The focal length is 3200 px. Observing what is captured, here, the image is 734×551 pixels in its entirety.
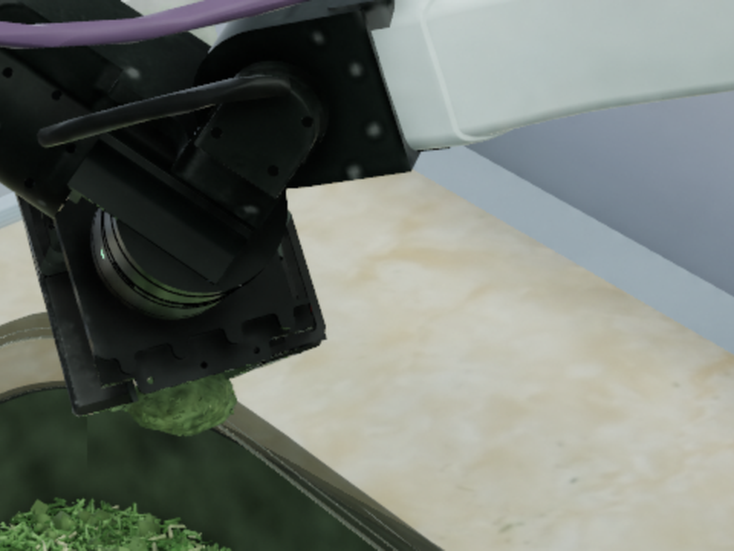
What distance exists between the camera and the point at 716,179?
1.665 metres

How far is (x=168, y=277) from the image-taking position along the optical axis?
1.035 meters

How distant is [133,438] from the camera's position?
1416mm

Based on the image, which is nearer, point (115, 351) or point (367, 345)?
point (115, 351)

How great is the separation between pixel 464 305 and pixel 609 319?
0.072 metres

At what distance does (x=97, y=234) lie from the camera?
3.637ft

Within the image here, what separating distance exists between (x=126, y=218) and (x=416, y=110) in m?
0.109

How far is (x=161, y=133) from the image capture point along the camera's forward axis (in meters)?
1.035

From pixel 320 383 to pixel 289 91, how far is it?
0.568 meters

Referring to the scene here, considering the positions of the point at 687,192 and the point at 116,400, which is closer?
the point at 116,400

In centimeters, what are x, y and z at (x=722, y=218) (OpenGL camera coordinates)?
(18.6, 3.0, -167.2)

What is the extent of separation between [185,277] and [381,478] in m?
0.444

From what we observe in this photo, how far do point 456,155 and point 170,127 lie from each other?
727 millimetres

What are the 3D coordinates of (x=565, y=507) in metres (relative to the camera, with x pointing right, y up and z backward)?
(0.089, -0.105, -1.445)

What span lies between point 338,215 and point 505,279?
0.105 m

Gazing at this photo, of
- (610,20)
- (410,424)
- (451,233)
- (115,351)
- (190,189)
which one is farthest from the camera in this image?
(451,233)

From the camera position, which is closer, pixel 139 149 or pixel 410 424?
pixel 139 149

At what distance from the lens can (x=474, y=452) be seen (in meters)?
1.481

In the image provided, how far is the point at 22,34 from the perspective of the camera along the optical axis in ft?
3.135

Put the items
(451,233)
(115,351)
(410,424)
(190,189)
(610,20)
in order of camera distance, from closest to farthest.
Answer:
1. (610,20)
2. (190,189)
3. (115,351)
4. (410,424)
5. (451,233)

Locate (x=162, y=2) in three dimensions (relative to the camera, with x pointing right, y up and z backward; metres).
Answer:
(-0.073, 0.097, -1.136)

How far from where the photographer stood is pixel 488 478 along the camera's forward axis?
4.804ft

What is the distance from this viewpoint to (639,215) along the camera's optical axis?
1.724 m
